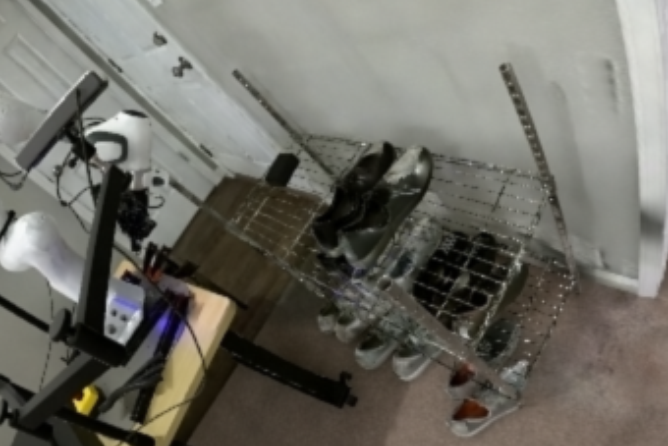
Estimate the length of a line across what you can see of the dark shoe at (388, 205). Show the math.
True size ≈ 31.3 cm
Edge pixels: (349, 263), (427, 149)
Size in pixels = sqrt((427 - 349)^2 + (263 - 149)^2) = 138 px
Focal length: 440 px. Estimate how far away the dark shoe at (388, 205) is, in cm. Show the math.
Distance = focal length * true size / size in pixels = 440 * 31.3 / 138 = 99.8 cm
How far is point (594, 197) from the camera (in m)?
0.850
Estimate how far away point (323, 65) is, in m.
1.060
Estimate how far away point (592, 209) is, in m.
0.890
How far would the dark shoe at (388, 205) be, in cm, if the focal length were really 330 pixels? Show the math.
Distance = focal length * true size / size in pixels = 330 * 31.3 / 138 = 74.8 cm
